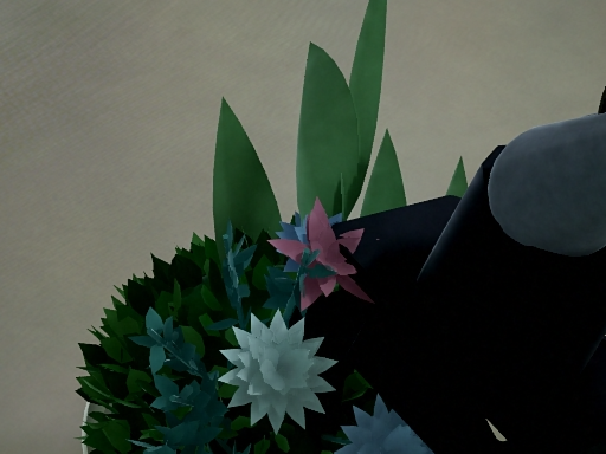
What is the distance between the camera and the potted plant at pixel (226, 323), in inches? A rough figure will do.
~27 inches
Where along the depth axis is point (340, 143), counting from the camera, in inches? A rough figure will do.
~27 inches
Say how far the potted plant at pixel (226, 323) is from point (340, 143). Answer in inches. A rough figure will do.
~3 inches
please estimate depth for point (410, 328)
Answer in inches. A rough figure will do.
~25 inches
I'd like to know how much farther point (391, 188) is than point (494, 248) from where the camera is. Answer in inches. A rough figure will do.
~4 inches
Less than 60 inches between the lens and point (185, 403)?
yes
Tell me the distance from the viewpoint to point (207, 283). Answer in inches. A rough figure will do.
~28 inches
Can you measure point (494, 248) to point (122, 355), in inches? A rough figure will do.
~6 inches
